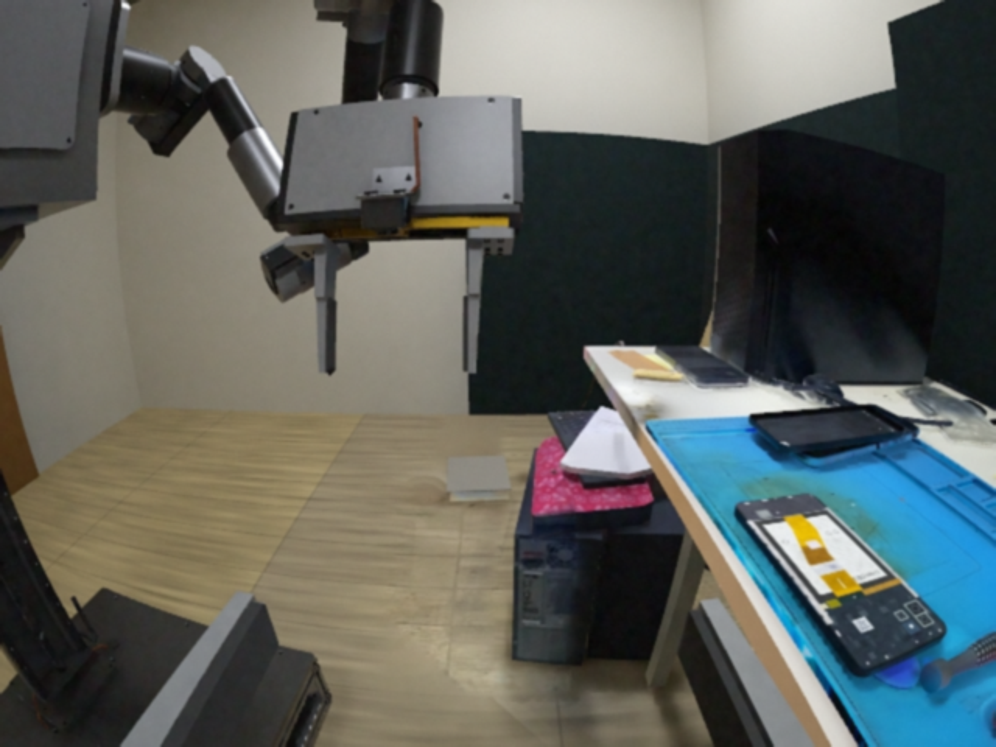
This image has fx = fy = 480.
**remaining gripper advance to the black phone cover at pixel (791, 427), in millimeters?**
309 millimeters

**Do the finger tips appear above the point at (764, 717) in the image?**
yes

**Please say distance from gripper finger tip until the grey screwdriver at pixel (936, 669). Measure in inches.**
9.0 inches

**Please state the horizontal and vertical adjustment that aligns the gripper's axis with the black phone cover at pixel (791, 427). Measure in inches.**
11.3 inches right / 3.1 inches down

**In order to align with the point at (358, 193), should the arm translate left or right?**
left

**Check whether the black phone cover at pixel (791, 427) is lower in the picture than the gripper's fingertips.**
no

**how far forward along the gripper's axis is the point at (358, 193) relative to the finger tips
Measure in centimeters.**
21.8 centimeters

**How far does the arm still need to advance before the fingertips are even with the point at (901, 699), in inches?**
0.8 inches

